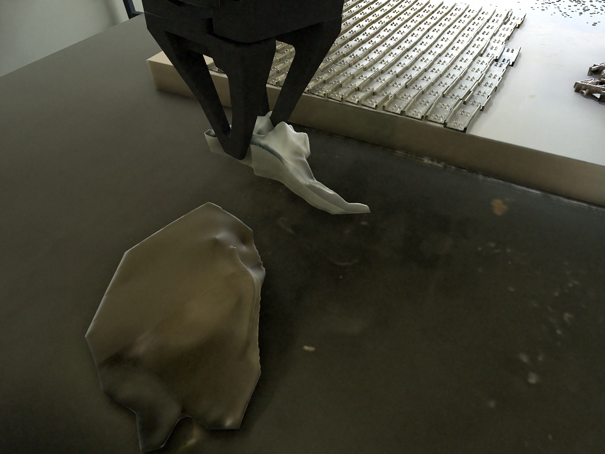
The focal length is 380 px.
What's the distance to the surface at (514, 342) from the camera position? The estimated depth of the surface at (514, 342) from the camera is 166mm.
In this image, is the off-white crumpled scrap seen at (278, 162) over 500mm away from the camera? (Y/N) N
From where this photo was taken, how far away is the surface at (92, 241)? The depth at the surface at (92, 241) is 213mm.
